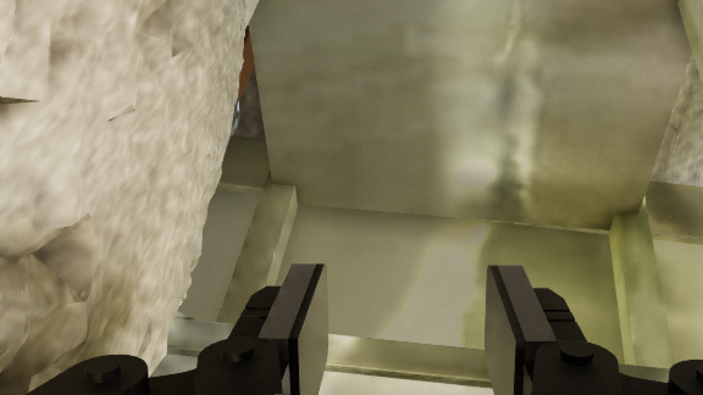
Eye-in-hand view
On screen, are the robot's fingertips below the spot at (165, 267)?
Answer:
Yes.
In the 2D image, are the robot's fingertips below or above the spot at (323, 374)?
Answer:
In the 2D image, the robot's fingertips are above the spot at (323, 374).
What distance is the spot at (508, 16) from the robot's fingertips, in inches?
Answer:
The gap from the gripper tips to the spot at (508, 16) is around 17.1 in.
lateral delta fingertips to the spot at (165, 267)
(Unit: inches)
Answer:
With respect to the gripper tips, the lateral displacement of the spot at (165, 267) is 2.3 in left.
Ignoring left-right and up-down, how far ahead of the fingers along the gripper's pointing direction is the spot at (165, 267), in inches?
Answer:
For the fingertips to be even with the spot at (165, 267), the arm must advance 1.0 in.
